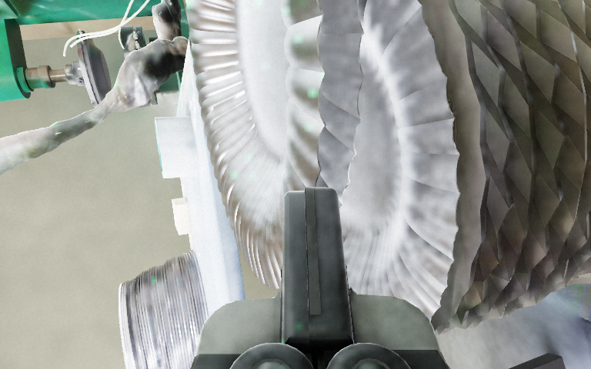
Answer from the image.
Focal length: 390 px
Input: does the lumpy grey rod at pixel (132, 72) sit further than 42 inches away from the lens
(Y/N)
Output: N.
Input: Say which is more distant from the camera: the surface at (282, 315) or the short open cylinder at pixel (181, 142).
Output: short open cylinder at pixel (181, 142)
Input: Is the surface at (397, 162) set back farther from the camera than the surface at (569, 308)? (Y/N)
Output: N.
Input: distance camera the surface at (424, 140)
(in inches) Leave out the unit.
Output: 5
